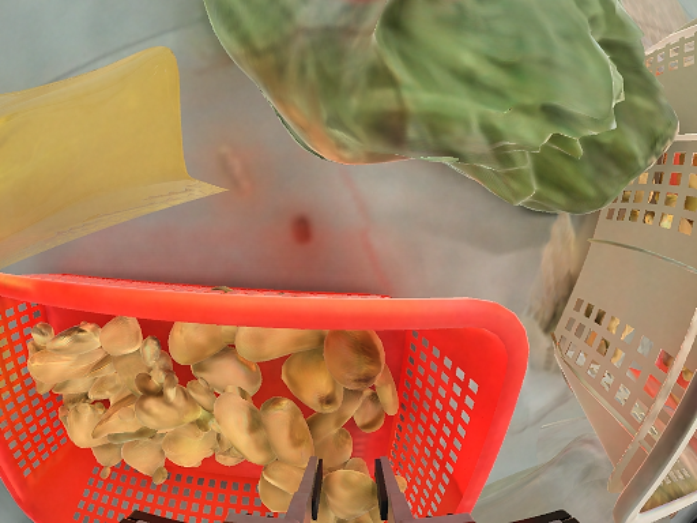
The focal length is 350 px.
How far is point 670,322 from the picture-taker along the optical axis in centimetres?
13.8

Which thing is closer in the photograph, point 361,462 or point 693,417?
point 693,417

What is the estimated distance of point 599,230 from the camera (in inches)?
9.22

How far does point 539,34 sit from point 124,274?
282 mm

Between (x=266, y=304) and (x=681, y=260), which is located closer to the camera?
(x=266, y=304)

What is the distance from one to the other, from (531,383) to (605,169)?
188 millimetres

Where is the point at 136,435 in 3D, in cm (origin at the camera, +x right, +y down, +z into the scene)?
(-14.1, 11.6, 18.8)

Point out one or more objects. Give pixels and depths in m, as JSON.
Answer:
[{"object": "yellow plastic bag", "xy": [104, 175], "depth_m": 0.136}, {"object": "ginger root", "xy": [339, 360], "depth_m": 0.191}]

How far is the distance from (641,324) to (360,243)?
189mm

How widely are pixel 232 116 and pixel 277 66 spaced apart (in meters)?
0.093

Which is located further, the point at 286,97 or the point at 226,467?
the point at 226,467

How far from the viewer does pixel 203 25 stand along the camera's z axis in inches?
7.31

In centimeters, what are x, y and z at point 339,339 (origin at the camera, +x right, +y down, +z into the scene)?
(-0.5, 4.2, 18.8)

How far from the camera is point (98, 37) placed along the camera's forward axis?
0.578ft

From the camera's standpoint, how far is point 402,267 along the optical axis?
0.768 ft

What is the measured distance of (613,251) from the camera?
209 mm

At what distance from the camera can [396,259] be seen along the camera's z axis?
23.3cm

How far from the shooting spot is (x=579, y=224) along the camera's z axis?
0.241 meters
